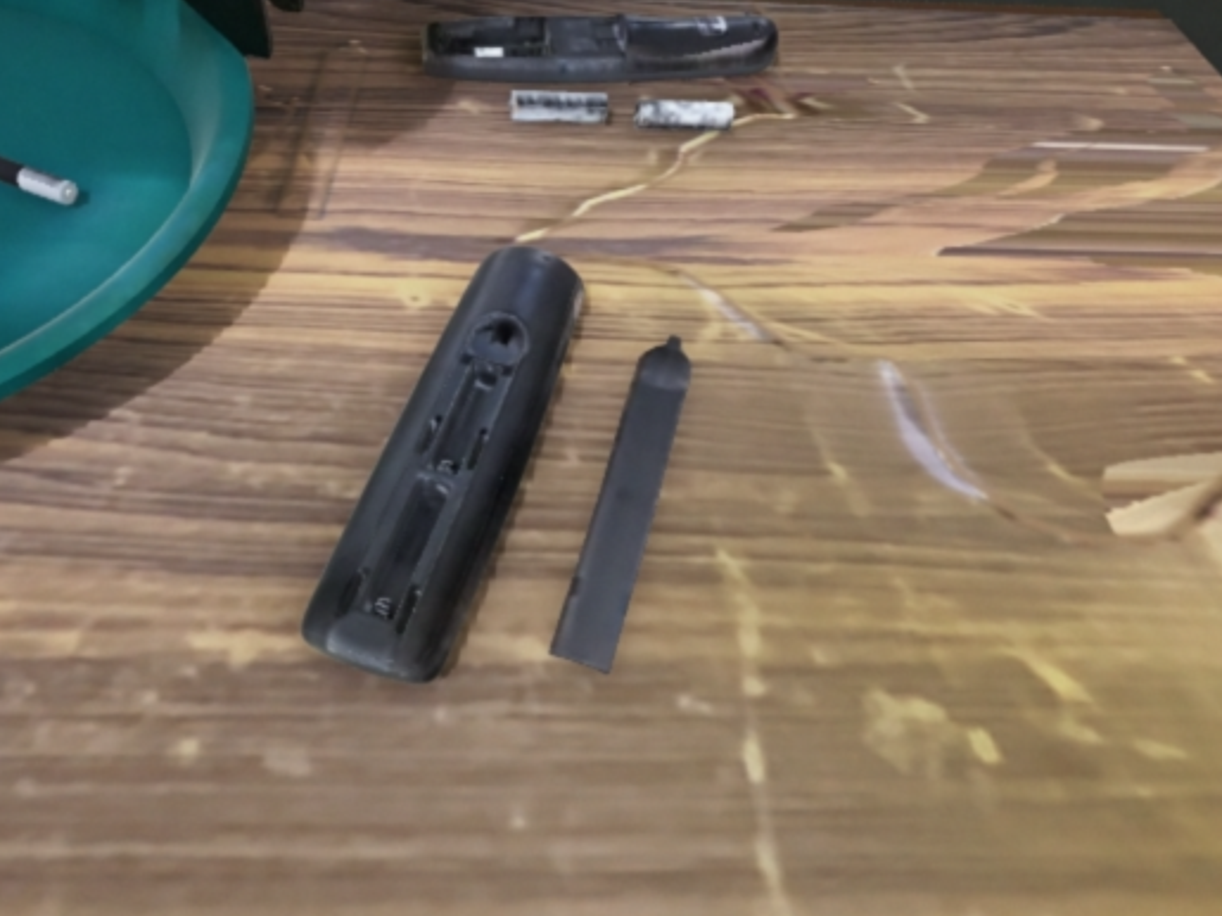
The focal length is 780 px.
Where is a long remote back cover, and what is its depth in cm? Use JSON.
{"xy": [577, 622], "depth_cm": 25.6}
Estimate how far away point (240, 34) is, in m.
0.300
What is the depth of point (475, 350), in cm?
30.0
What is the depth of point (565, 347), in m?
0.314
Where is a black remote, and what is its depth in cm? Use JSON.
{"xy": [416, 611], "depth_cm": 23.7}
